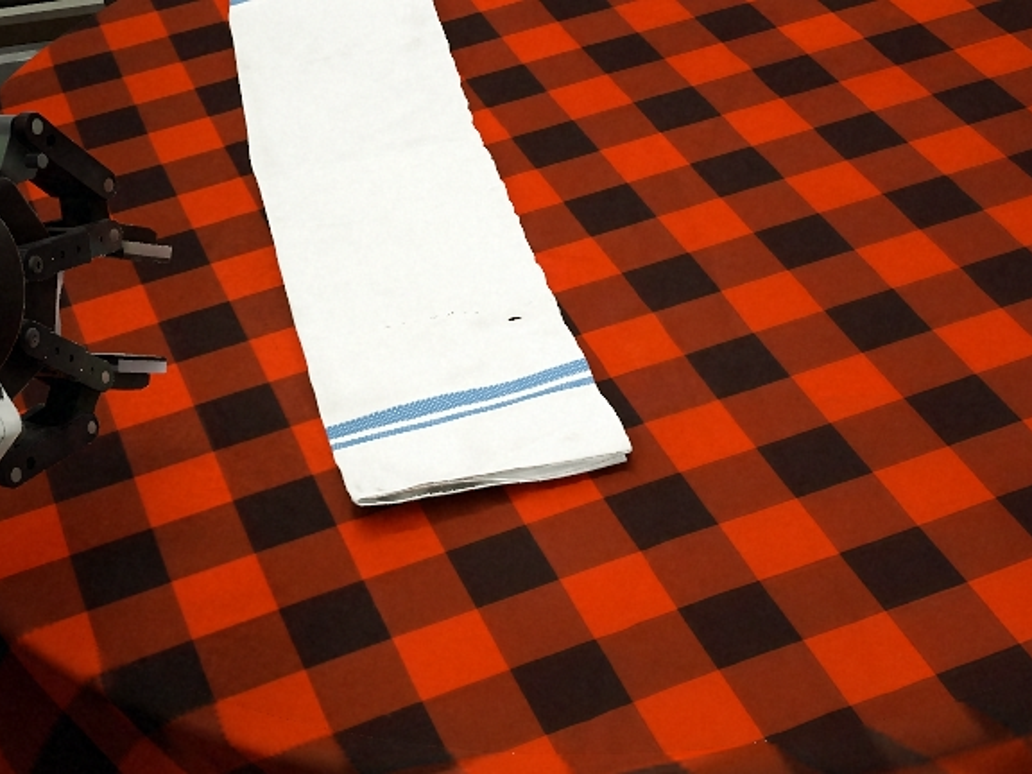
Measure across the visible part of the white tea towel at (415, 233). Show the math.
Physical size ≈ 13.9 cm
Edge pixels: (281, 272), (514, 206)
Size in pixels = √((514 − 281)² + (272 − 206)²) = 242 px
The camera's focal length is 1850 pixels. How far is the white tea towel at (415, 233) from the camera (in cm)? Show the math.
Distance = focal length × physical size ÷ size in pixels = 1850 × 13.9 ÷ 242 = 106.3 cm
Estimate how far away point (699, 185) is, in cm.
108.3
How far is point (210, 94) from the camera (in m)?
1.217
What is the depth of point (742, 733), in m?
0.770
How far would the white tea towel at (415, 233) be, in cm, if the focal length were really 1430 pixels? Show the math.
Distance = focal length × physical size ÷ size in pixels = 1430 × 13.9 ÷ 242 = 82.1 cm
